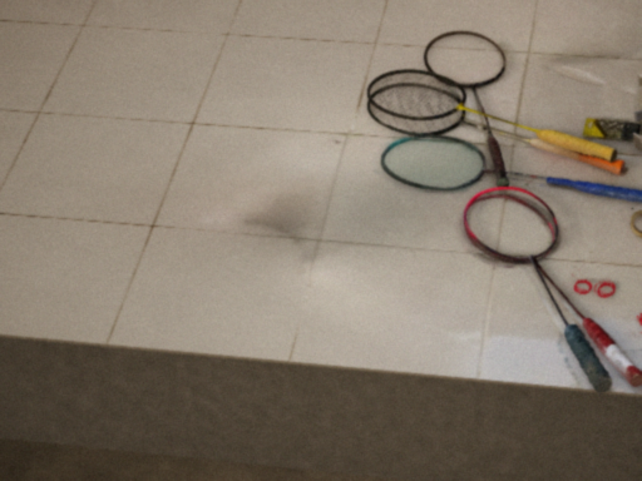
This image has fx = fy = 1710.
> How far off is the drill bit case located at <622, 130> from whoever took this picture?
around 4.09 m
> Check whether the distance from the camera to the blue grip racket located at <400, 158> is below 3 m.
no
> What's the camera's distance to the yellow grip racket located at <579, 143>?
around 4.00 m
